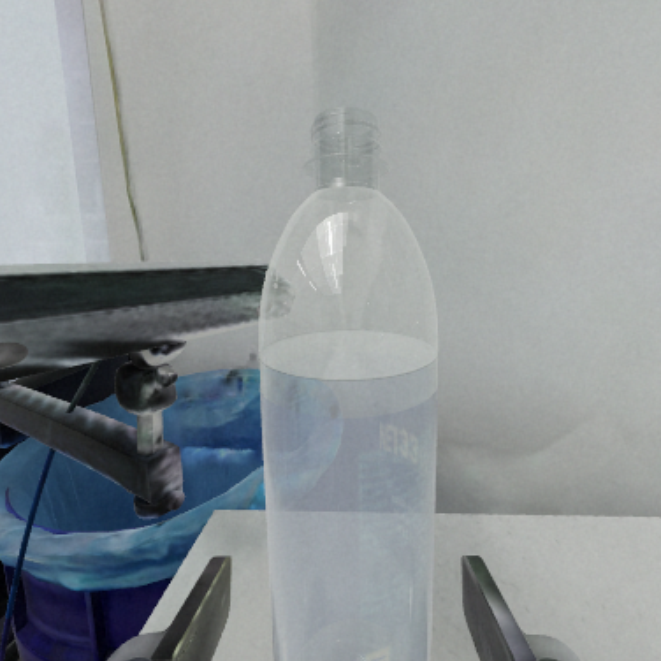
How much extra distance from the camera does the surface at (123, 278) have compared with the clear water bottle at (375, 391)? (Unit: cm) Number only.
6.8
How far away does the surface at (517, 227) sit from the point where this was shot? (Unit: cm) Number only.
43.9
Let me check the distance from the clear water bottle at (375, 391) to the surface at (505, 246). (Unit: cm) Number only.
48.7
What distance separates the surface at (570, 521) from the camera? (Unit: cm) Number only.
28.0
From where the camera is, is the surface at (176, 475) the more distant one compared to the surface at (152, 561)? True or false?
false
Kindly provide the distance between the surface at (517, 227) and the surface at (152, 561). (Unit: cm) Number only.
63.4
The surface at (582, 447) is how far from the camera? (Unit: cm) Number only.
43.5
